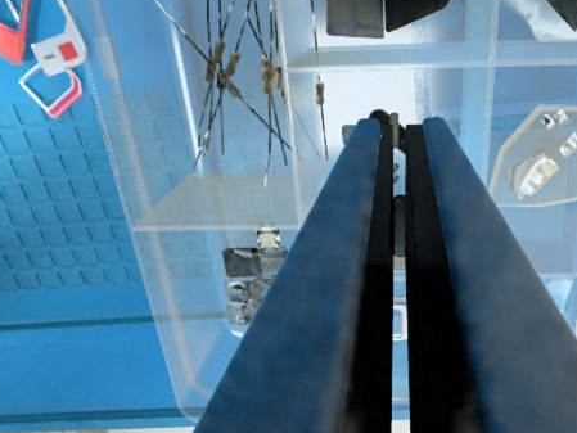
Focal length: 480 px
> closest to cam between point [181, 422] and the resistors at [230, 67]? Use a full sentence.
Between point [181, 422] and the resistors at [230, 67], the one closer to the camera is the resistors at [230, 67].
> Which has more distance from the camera: the grey rectangular plate at [364, 19] or point [26, 113]? Use a full sentence.
Checking point [26, 113] against the grey rectangular plate at [364, 19], the farther from the camera turns out to be point [26, 113].
> Which is nearer to the camera, would you say: point [75, 136] or point [163, 371]? Use a full sentence.
Weighing point [75, 136] against point [163, 371] for camera distance, the nearer is point [75, 136].
> Compare point [381, 184] with point [312, 423]: which one is closer to the camera? Use a full sentence.
Of point [381, 184] and point [312, 423], the lower depth value goes to point [312, 423].
